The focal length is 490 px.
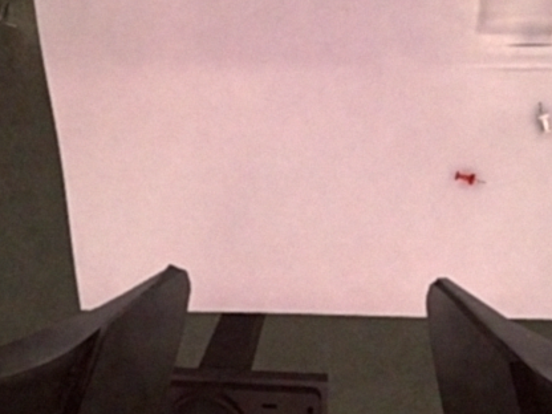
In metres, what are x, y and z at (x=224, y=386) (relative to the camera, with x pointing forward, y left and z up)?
(0.427, 0.044, -0.155)

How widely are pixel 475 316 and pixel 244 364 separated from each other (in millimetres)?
419

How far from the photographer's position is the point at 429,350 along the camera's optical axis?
3.641ft

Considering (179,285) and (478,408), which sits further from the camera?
(179,285)

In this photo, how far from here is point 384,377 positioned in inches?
44.98

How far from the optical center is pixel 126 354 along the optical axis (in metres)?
0.105

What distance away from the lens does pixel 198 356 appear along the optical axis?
1181 mm

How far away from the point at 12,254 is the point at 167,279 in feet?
3.864

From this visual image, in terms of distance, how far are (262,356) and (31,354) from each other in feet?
3.696

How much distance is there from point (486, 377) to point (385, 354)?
109.4 cm

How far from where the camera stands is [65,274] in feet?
3.788

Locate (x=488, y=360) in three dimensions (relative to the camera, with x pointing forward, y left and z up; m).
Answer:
(0.095, -0.042, -0.030)

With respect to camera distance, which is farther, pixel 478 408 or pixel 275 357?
pixel 275 357

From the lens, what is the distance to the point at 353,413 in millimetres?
1180

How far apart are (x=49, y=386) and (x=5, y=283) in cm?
126.0

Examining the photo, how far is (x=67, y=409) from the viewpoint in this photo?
8.7 cm

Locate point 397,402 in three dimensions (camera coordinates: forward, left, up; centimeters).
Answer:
(115.9, -28.9, -46.5)

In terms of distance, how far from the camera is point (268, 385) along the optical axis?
0.427 metres

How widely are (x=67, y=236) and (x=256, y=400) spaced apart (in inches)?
33.19

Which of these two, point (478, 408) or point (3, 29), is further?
point (3, 29)

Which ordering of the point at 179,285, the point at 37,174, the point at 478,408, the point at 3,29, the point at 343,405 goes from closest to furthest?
1. the point at 478,408
2. the point at 179,285
3. the point at 3,29
4. the point at 37,174
5. the point at 343,405

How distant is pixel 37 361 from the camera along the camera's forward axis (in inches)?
3.15

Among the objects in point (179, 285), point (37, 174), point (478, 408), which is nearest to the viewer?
point (478, 408)
